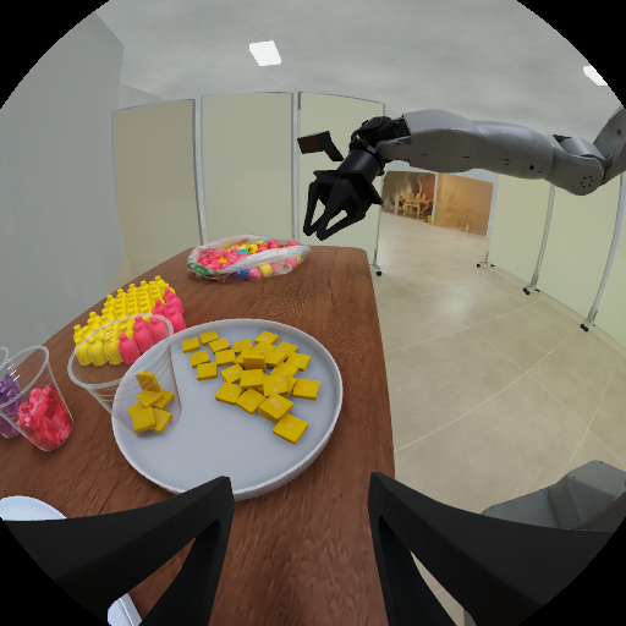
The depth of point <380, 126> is 323 millimetres.
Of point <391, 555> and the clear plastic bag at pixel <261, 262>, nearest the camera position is point <391, 555>.
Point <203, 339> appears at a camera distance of 306 millimetres.
